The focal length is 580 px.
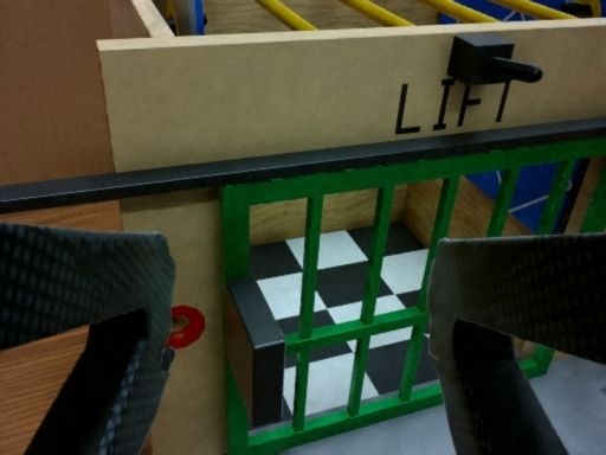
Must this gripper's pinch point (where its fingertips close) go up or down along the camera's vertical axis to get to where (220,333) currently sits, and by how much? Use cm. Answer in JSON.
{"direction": "down", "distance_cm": 2.9}

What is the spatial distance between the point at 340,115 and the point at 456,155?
4.3 cm

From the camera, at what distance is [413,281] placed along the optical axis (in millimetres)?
360

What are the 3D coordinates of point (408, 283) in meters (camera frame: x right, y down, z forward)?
(0.065, 0.034, 0.357)

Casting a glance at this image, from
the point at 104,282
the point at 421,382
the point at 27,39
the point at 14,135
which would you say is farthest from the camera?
the point at 14,135

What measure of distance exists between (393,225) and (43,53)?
28.2 cm

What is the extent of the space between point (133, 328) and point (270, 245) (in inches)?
12.14

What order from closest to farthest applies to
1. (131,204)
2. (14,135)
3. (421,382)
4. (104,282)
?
(104,282) < (131,204) < (421,382) < (14,135)

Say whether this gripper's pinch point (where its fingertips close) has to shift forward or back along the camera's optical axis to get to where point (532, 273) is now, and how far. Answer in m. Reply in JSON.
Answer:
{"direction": "back", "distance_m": 0.034}

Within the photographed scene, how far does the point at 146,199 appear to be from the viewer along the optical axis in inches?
6.55

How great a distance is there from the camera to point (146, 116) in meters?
0.154

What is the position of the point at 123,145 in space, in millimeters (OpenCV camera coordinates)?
(-48, -22, 156)

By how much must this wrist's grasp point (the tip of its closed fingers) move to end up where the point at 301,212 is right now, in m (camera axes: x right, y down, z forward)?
(-0.001, -0.018, 0.296)

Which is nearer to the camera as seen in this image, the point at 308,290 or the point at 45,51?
the point at 308,290

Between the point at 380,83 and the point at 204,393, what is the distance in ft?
0.422

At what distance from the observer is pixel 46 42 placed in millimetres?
422

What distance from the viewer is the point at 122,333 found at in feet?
0.245

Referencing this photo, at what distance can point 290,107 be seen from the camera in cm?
16.7

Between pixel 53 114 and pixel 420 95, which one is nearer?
pixel 420 95

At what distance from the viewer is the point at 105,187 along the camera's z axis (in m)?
0.152

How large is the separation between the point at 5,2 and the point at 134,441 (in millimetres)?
416

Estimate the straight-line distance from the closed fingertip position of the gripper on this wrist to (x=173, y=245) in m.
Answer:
0.100

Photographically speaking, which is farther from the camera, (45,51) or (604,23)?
(45,51)

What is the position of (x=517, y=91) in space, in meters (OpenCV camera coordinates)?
(0.071, -0.045, 0.194)

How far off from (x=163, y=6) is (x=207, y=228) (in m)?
0.075

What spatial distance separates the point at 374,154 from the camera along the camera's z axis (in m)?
0.177

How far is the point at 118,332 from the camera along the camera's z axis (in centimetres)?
7.5
